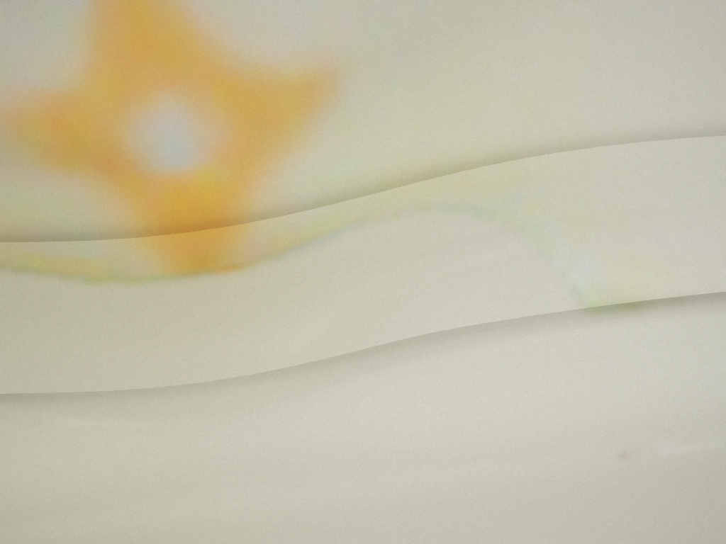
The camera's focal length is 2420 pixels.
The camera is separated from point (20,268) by nineteen inches.
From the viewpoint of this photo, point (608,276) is twenty inches away.
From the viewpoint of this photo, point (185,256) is nineteen inches away.
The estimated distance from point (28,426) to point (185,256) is two inches.
